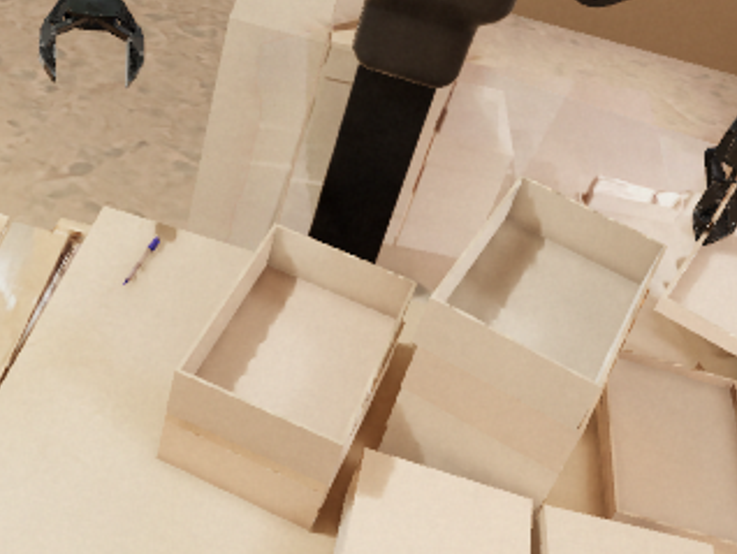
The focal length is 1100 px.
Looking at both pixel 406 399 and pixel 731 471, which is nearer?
pixel 406 399

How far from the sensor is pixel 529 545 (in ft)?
4.729

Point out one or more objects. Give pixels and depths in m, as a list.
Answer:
- light beige box [295,311]: 1.643 m

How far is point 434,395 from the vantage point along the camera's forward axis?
58.46 inches

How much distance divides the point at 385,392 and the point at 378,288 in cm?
17.1

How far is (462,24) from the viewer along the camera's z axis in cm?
169.2

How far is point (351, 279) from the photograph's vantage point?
167.0 cm

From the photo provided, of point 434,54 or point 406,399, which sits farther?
point 434,54

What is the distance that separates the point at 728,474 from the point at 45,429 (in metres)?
1.034

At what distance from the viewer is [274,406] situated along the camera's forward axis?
1.493 metres

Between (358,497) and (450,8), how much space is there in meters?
0.741

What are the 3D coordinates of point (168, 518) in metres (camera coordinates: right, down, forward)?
(-0.264, 0.318, 1.442)

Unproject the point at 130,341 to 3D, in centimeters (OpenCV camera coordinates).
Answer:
(-36.1, 9.9, 165.3)

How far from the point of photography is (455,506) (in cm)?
145.6

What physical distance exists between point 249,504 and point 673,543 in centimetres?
56.6

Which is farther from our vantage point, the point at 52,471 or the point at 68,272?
the point at 68,272

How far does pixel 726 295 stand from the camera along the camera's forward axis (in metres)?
1.408

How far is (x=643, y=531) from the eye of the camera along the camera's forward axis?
151.1cm
